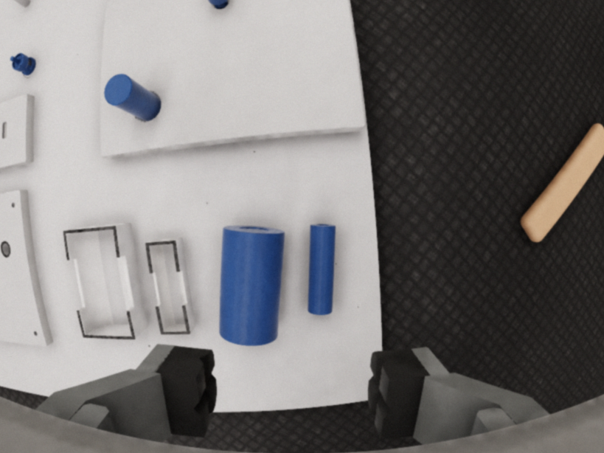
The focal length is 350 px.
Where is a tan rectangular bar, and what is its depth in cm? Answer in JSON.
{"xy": [575, 178], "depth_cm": 19.4}
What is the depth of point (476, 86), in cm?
20.0
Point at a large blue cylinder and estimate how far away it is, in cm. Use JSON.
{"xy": [254, 257], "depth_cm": 16.2}
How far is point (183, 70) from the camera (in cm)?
17.2
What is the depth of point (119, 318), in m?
0.19
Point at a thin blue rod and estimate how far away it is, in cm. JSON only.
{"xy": [318, 268], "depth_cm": 18.2}
